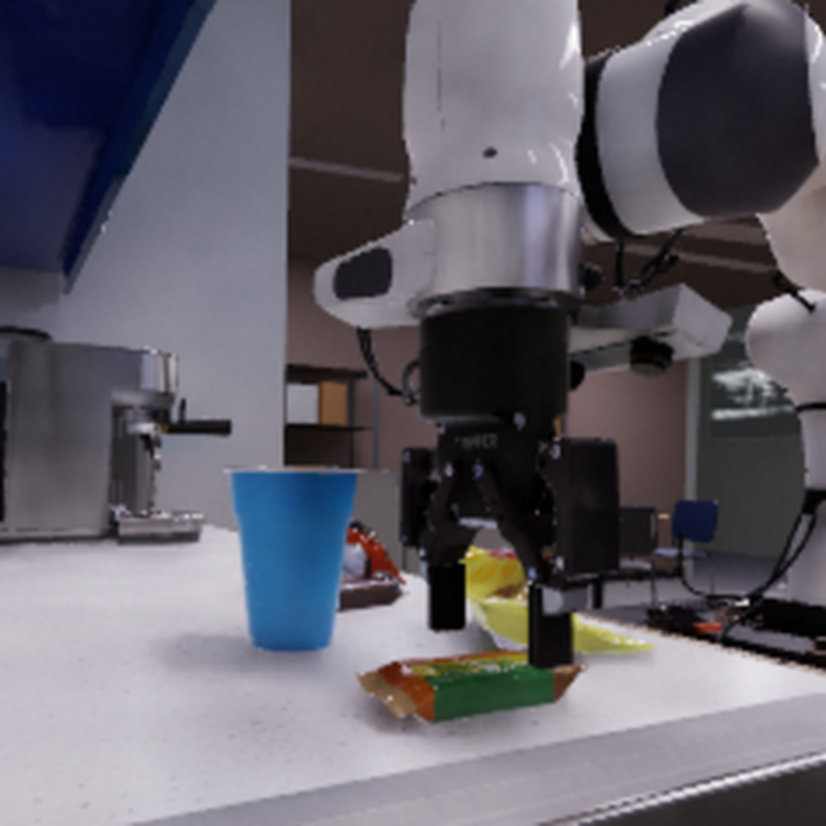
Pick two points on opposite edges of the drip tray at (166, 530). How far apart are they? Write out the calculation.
Actual span ≈ 12.2 cm
Edges: (119, 526), (202, 526)
Span in pixels = 202 - 119 = 83 px
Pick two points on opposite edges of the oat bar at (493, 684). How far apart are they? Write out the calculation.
Actual span ≈ 10.9 cm
Edges: (368, 696), (577, 677)
Span in pixels = √((577 - 368)² + (696 - 677)²) = 210 px
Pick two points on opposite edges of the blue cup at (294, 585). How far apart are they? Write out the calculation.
Actual span ≈ 11.6 cm
Edges: (294, 469), (294, 650)
Span in pixels = 650 - 469 = 181 px
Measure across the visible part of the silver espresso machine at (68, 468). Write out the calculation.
Actual span ≈ 28.6 cm
Edges: (65, 542), (74, 343)
Span in pixels = √((74 - 65)² + (542 - 343)²) = 199 px
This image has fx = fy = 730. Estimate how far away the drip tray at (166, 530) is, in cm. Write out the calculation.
Depth = focal length × actual span / span in pixels = 730 × 12.2 / 83 = 107.3 cm
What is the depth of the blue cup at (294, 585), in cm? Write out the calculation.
Depth = focal length × actual span / span in pixels = 730 × 11.6 / 181 = 46.8 cm
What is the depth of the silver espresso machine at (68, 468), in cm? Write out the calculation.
Depth = focal length × actual span / span in pixels = 730 × 28.6 / 199 = 104.9 cm
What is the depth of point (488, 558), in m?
0.539
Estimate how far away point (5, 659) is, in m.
0.440
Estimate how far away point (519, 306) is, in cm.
33.3
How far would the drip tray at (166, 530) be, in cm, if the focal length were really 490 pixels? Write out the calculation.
Depth = focal length × actual span / span in pixels = 490 × 12.2 / 83 = 72.0 cm
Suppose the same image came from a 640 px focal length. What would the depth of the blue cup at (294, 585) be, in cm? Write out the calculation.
Depth = focal length × actual span / span in pixels = 640 × 11.6 / 181 = 41.0 cm
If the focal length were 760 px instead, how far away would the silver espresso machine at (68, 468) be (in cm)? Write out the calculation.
Depth = focal length × actual span / span in pixels = 760 × 28.6 / 199 = 109.2 cm
